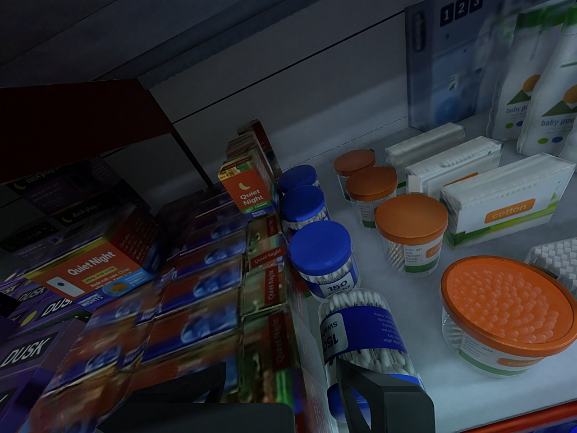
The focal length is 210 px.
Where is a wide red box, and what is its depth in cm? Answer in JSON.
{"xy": [68, 270], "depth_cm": 25.9}
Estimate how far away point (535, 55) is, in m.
0.288
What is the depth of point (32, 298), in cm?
38.4
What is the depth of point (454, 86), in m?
0.414
